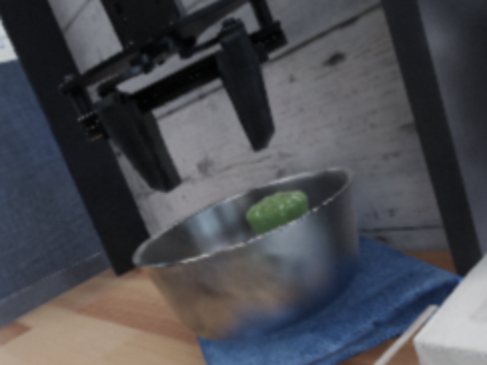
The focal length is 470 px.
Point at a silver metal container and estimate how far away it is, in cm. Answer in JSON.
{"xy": [271, 281], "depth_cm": 18.7}
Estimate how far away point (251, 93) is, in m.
0.20
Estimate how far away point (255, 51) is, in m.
0.20
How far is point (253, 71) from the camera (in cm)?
19.7
